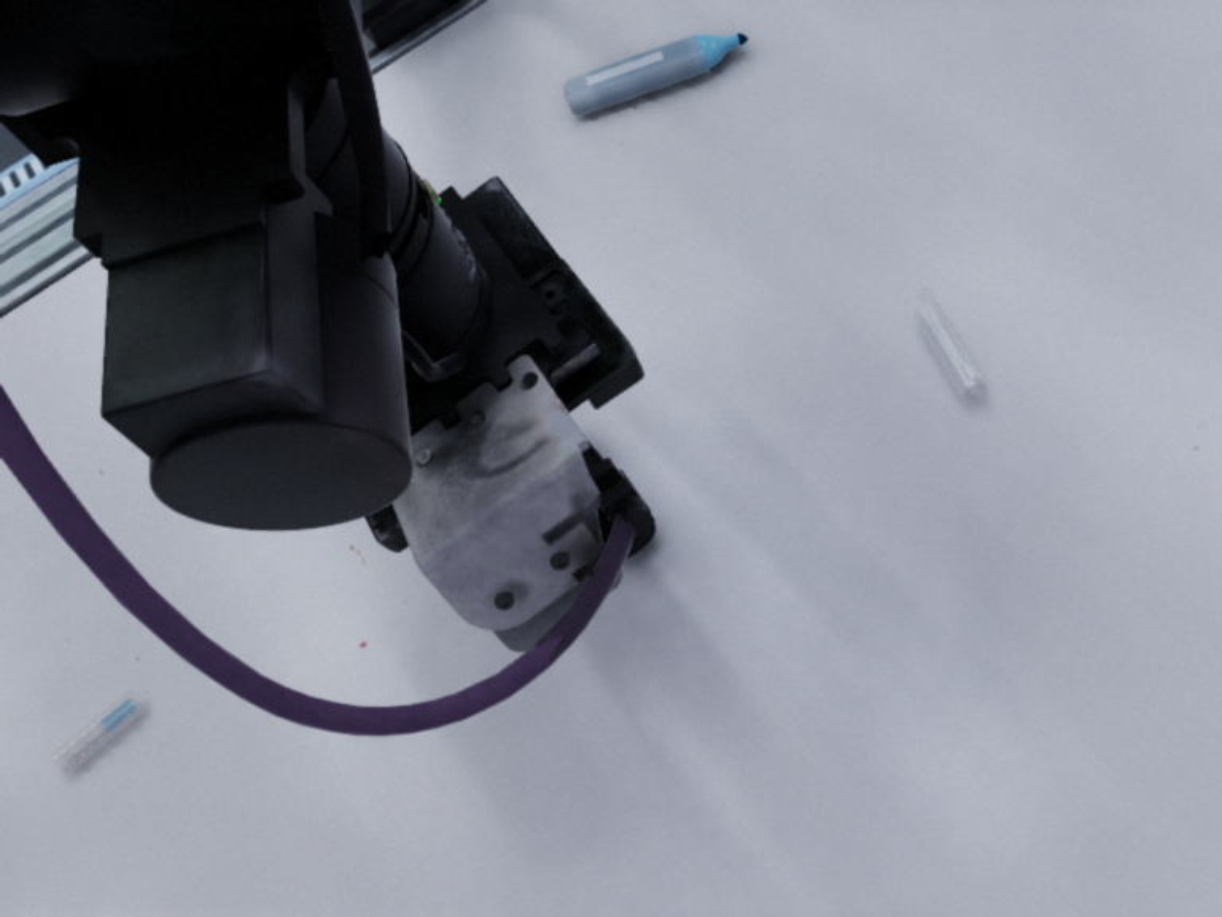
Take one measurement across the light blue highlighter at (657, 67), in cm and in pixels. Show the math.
True size ≈ 10.5 cm
Edge pixels: (566, 100), (747, 36)
Apparent size = √((747 - 566)² + (100 - 36)²) = 192 px
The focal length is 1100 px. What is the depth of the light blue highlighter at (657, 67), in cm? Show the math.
Distance = focal length · true size / apparent size = 1100 · 10.5 / 192 = 60.2 cm
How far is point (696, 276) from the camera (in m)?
0.53
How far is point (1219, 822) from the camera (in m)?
0.36
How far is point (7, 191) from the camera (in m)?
0.72
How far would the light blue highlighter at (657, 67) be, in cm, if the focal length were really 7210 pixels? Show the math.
Distance = focal length · true size / apparent size = 7210 · 10.5 / 192 = 394.3 cm
